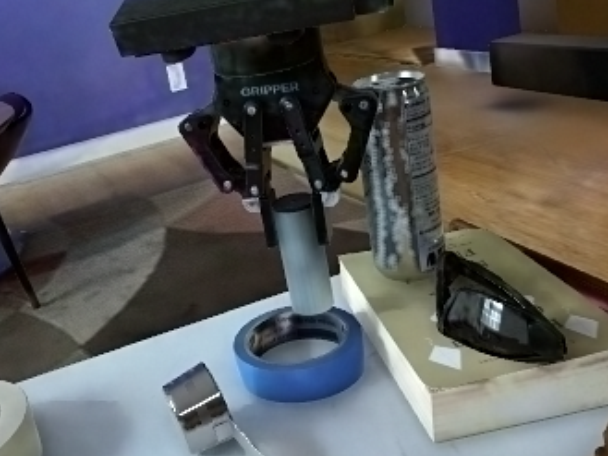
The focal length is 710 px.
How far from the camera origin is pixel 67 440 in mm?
499

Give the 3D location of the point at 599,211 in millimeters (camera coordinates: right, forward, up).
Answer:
(675, 1740, 44)

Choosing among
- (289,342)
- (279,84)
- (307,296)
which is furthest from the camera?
(289,342)

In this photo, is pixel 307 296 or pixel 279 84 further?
pixel 307 296

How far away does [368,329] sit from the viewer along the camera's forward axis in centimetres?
56.6

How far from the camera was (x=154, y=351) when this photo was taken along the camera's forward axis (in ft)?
1.950

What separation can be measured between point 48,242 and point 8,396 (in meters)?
1.664

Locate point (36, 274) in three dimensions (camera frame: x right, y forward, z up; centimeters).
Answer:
(-71.1, 185.1, -12.5)

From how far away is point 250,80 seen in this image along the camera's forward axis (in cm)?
45.5

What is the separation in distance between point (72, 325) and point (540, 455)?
1.286 m

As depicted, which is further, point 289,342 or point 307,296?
point 289,342

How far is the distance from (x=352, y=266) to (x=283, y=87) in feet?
0.667

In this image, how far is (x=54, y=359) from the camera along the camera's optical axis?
1426mm

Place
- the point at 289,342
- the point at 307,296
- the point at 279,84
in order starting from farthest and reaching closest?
the point at 289,342 → the point at 307,296 → the point at 279,84

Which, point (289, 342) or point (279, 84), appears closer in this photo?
point (279, 84)

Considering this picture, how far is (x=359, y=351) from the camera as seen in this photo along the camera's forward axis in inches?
20.52

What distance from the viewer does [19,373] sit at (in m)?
1.392

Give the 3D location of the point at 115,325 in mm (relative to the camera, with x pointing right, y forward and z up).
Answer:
(-404, 1519, -209)

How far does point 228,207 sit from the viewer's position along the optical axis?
82.58 inches

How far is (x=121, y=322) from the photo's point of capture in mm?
1531

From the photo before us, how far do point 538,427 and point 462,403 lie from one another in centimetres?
4.8

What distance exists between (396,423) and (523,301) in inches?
4.51

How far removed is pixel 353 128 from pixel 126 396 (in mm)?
265
